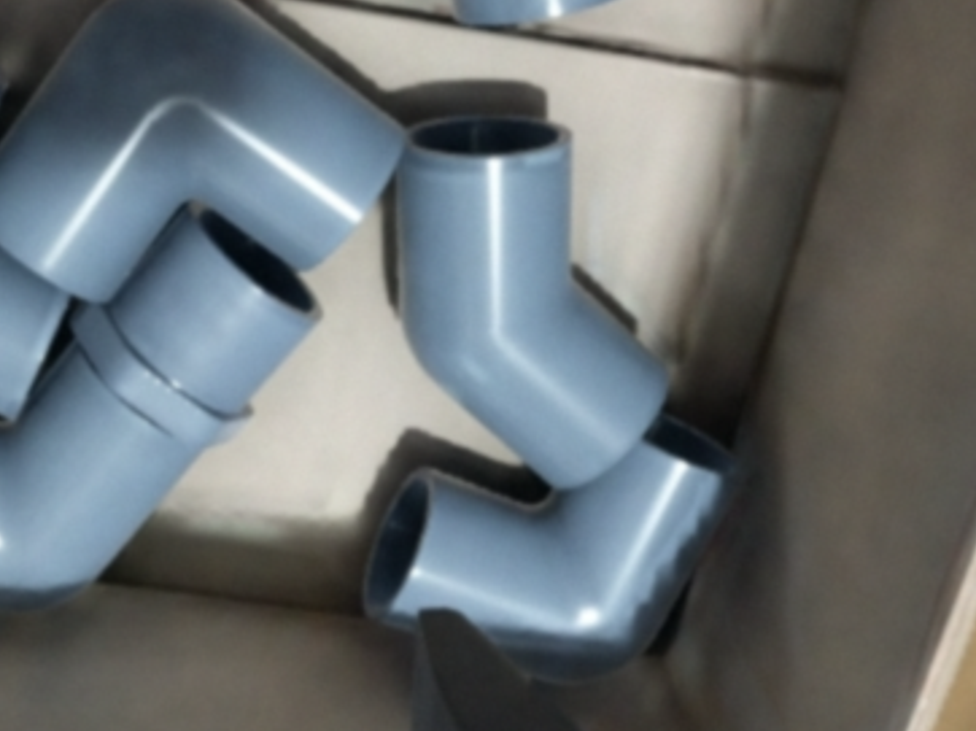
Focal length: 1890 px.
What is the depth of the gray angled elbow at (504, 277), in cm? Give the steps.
Physical size ≈ 5.9 cm
Opposite edges: (441, 118), (587, 482)
Apparent size = √((587 − 441)² + (482 − 118)²) = 392 px
Depth = focal length × physical size / apparent size = 1890 × 5.9 / 392 = 28.4 cm
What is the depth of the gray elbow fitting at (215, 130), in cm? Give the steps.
Physical size ≈ 4.6 cm
Opposite edges: (88, 300), (285, 38)
Apparent size = √((285 − 88)² + (300 − 38)²) = 328 px
Depth = focal length × physical size / apparent size = 1890 × 4.6 / 328 = 26.5 cm
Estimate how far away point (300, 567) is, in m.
0.32
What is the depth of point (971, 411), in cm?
23.2
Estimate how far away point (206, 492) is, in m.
0.31
